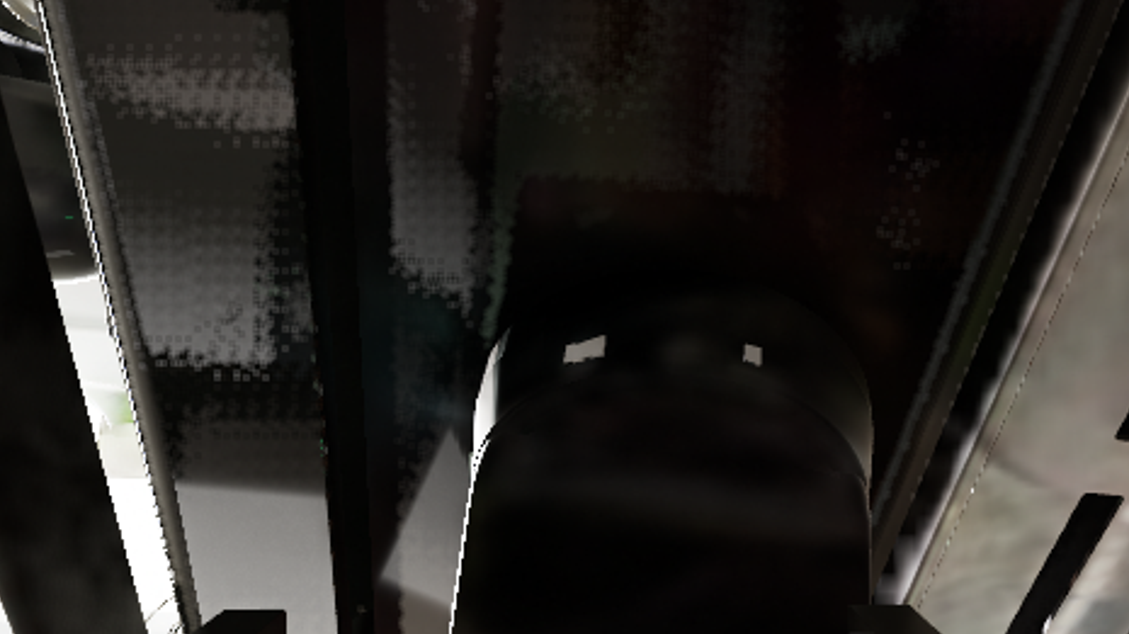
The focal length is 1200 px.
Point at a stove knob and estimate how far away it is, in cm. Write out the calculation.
Pixel: (613, 545)
Opposite edges: (468, 473), (871, 519)
Apparent size = √((871 − 468)² + (519 − 473)²) = 406 px
Actual size ≈ 4.8 cm
Depth = focal length × actual size / apparent size = 1200 × 4.8 / 406 = 14.2 cm
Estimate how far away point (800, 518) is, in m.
0.141
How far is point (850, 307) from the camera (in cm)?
15.1
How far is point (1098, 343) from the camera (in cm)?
14.8
